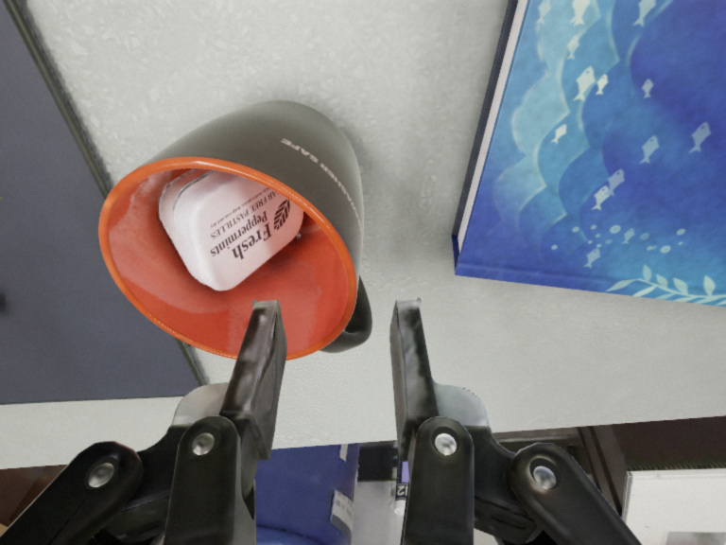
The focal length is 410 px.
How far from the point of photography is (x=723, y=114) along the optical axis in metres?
0.137

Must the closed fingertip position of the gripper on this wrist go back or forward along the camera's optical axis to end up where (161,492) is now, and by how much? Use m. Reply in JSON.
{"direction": "back", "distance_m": 0.045}

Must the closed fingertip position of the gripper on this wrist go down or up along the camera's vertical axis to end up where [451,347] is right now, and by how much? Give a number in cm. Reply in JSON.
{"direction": "down", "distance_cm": 3.5}

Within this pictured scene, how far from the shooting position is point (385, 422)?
1.134 feet

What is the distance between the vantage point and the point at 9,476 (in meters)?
1.382

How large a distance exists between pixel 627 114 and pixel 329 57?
0.115m

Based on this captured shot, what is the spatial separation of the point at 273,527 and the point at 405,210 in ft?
4.044

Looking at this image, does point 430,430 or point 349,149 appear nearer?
point 430,430

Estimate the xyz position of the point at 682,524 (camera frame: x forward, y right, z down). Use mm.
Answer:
(1019, 798, 630)

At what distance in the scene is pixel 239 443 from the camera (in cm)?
8.7

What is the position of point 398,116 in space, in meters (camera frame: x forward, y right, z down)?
(0.183, 0.016, -0.070)

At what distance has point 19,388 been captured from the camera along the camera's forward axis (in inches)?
12.91

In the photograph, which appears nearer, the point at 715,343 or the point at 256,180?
the point at 256,180

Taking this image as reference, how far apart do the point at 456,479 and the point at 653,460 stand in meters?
1.141

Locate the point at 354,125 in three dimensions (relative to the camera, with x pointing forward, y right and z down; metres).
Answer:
(0.188, -0.004, -0.068)

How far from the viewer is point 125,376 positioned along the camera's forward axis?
1.051 ft

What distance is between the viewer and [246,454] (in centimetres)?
9.2

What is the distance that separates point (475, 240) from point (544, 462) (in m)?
0.111

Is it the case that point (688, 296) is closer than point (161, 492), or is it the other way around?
point (161, 492)

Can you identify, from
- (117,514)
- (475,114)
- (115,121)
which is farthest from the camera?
(115,121)

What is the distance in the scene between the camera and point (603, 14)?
12.3 centimetres

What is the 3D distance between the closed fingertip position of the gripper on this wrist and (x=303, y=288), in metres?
0.067

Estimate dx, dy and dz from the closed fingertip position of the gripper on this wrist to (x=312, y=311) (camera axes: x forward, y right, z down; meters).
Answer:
(0.048, -0.014, 0.001)

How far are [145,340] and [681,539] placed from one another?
5.089ft

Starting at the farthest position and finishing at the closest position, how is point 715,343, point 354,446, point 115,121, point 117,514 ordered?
point 354,446 > point 715,343 > point 115,121 > point 117,514

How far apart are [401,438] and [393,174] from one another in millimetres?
136

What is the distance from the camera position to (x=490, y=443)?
89 millimetres
